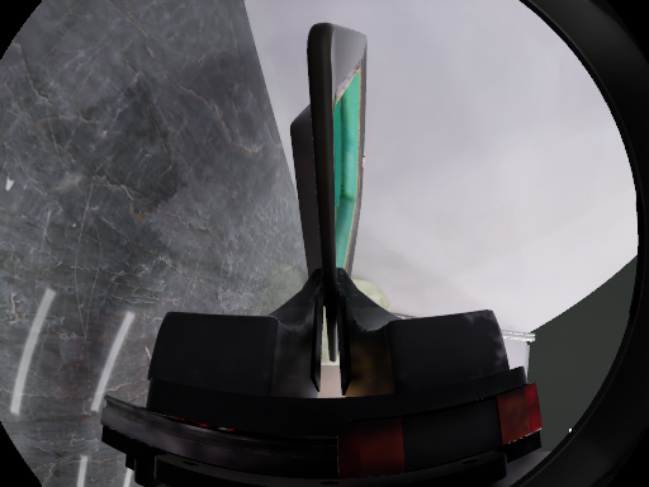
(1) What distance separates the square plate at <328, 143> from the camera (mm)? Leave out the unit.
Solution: 65
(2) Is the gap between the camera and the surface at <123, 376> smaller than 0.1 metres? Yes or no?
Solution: No
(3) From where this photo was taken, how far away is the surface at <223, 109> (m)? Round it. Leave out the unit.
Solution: 0.26
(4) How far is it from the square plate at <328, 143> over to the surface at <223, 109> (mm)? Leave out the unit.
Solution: 269
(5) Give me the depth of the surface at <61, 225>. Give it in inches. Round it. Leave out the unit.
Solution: 5
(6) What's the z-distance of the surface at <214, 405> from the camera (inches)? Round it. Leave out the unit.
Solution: 1
